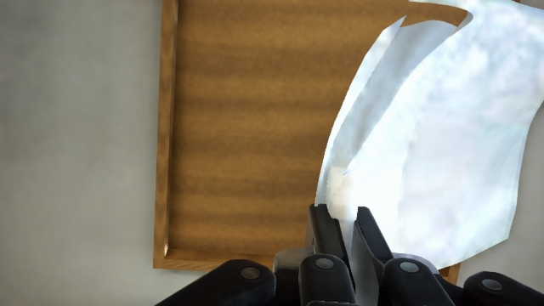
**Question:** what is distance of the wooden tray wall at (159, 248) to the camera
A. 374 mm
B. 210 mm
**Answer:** A.

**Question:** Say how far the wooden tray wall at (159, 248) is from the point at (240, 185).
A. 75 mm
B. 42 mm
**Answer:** A.

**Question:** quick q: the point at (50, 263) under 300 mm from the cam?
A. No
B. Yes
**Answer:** A.

